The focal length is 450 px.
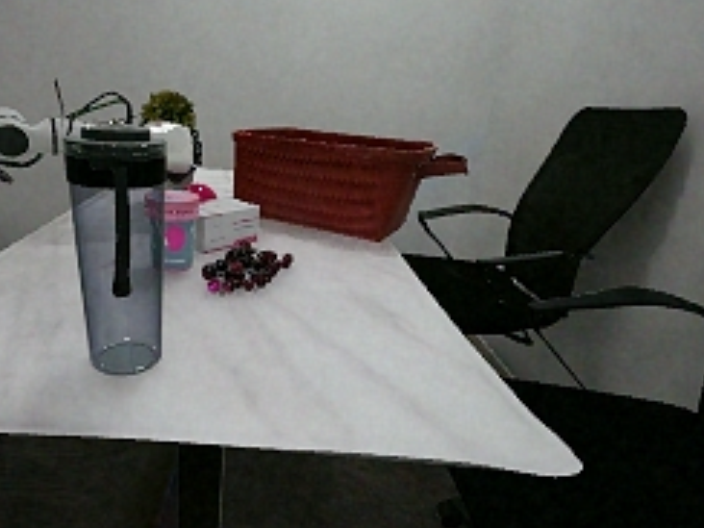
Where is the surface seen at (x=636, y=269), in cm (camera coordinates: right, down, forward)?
(67.2, 2.4, 137.9)

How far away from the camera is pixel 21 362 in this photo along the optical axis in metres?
0.346

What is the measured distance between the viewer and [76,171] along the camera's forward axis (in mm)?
291

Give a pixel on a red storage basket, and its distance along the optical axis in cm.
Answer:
[278, 180], 87.2 cm

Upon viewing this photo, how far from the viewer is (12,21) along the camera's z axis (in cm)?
172.4

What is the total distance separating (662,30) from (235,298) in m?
1.370

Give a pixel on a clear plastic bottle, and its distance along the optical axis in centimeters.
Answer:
[128, 235], 30.5 centimeters

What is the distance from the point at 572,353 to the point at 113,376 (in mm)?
1476

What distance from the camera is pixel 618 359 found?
4.585 feet

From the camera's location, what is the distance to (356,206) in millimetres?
847

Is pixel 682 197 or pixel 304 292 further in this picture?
pixel 682 197

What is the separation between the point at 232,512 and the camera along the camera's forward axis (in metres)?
1.053

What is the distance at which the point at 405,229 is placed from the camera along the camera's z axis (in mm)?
2383

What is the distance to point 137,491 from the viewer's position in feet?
3.369

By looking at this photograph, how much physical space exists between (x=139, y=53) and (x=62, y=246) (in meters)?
1.650

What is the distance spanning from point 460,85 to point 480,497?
187.0 centimetres

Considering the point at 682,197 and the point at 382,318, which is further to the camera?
the point at 682,197

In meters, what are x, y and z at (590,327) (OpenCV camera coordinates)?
(0.628, 0.193, 1.511)

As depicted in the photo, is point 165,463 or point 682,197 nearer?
point 165,463
